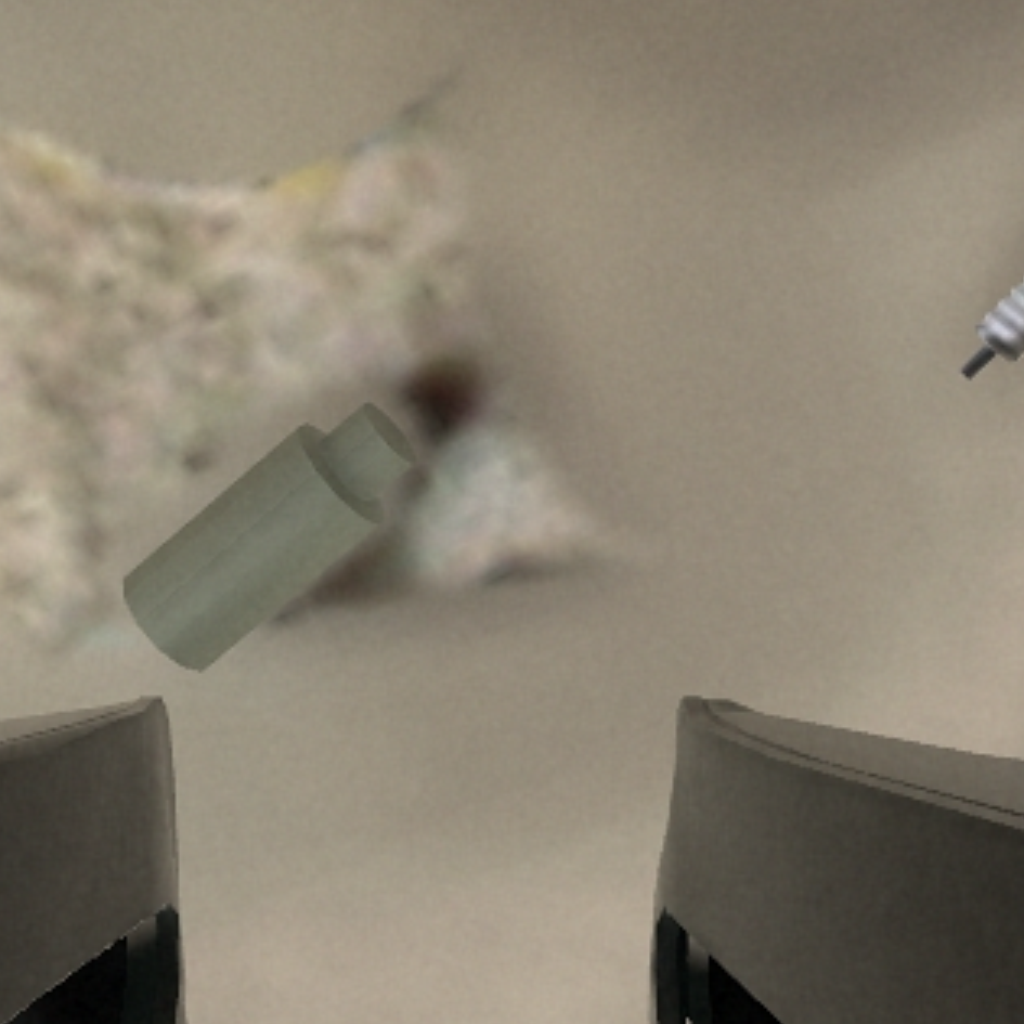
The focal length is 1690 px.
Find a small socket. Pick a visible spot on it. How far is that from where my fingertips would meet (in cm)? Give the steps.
Where the fingertips would meet: at (410, 824), depth ≈ 8.6 cm
Small socket: at (167, 603), depth ≈ 33.6 cm
Ahead = object depth - fingertip depth = 33.6 - 8.6 = 25.0 cm
Right of the fingertips ≈ -5.3 cm
Down from the fingertips ≈ 0.7 cm
Distance = √(ahead² + right² + down²) = √(25.0² + (-5.3)² + 0.7²) = 25.6 cm
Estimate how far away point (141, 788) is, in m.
0.074
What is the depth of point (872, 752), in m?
0.061
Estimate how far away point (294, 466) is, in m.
0.329
